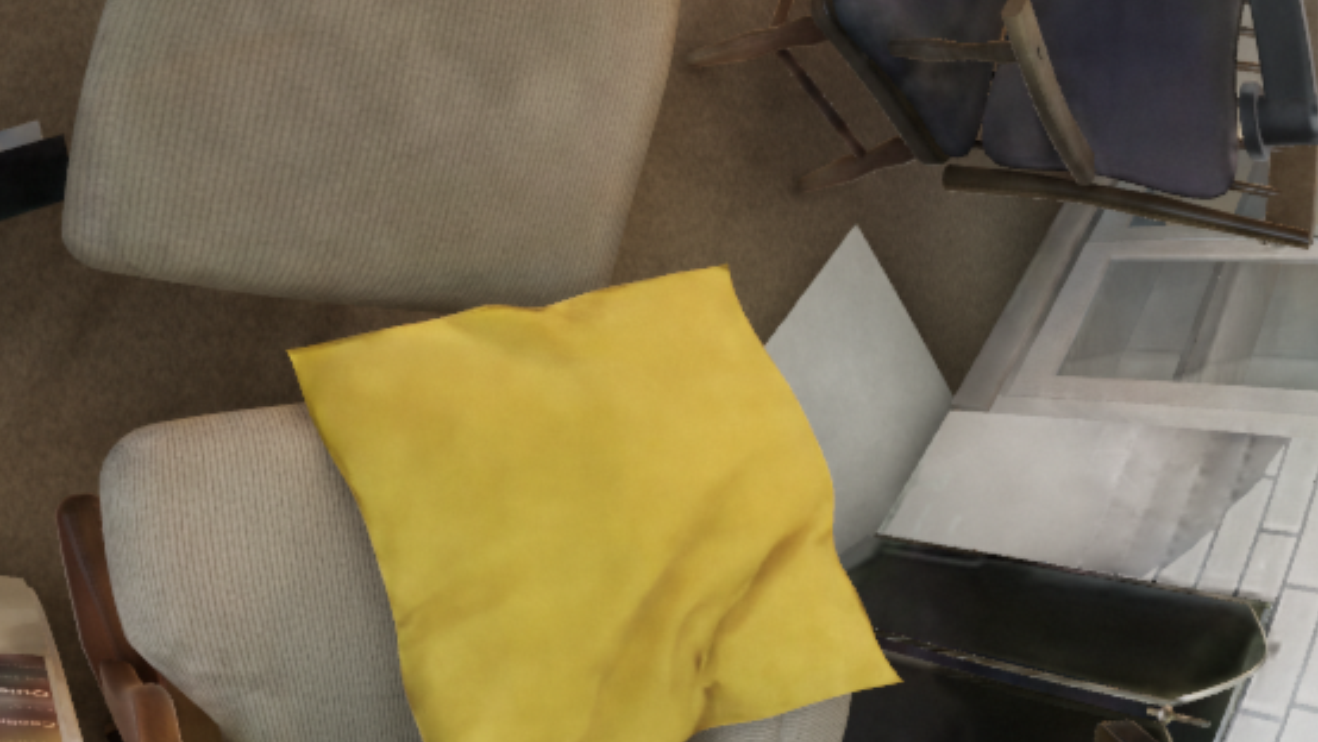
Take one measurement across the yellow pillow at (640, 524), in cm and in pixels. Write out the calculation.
Real size ≈ 36.7 cm
Endpoints: (390, 601), (827, 468)
Size in the image = √((827 − 390)² + (601 − 468)²) = 457 px
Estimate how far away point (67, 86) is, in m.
0.901
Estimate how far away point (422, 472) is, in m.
0.670
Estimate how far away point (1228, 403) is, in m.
1.521
